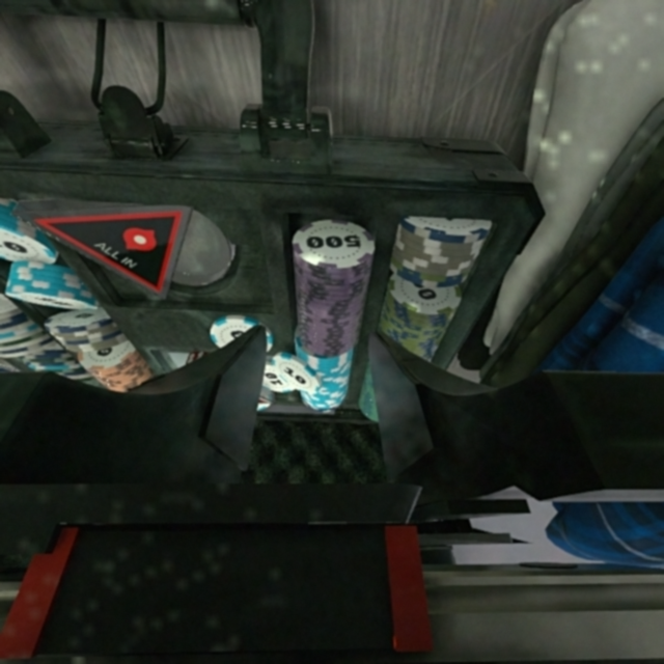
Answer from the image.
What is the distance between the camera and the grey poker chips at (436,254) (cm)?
12.4 centimeters
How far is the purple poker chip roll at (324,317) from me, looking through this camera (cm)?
15.5 centimeters
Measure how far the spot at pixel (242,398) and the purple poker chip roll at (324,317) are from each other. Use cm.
6.4 centimeters
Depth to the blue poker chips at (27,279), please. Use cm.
15.5 centimeters
